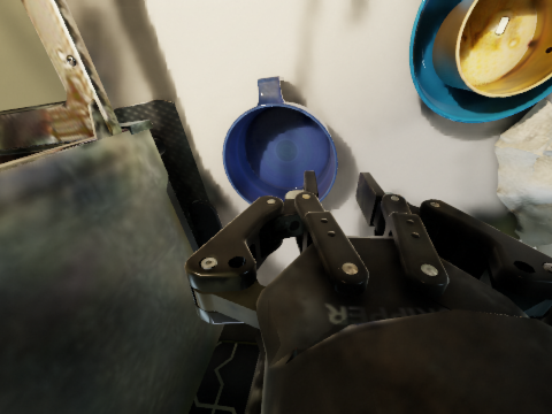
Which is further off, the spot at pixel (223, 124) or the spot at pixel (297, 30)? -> the spot at pixel (223, 124)
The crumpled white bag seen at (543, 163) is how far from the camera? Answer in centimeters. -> The camera is 19 cm from the crumpled white bag seen at (543, 163).
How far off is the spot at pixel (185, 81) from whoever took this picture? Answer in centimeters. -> 25 cm or so.
